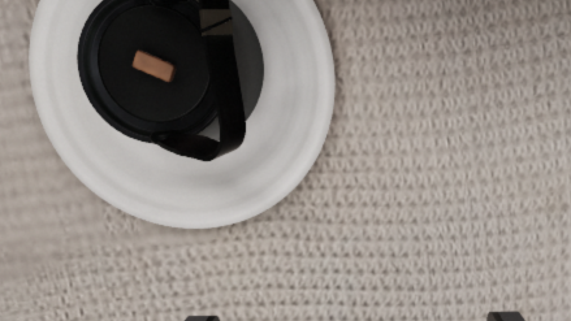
i need the depth for the black kettle @ (230,83)
(Unit: centimetres) Digits only. 29.1
i need the depth for the spot at pixel (182,243)
(Unit: centimetres) Digits only. 41.4
i need the depth for the spot at pixel (533,308)
(Unit: centimetres) Digits only. 38.6
i need the depth for the spot at pixel (515,170)
(Unit: centimetres) Digits only. 37.6
i need the depth for the spot at pixel (129,120)
(Unit: centimetres) Digits only. 35.2
i need the depth for the spot at pixel (494,103)
(Unit: centimetres) Digits only. 37.4
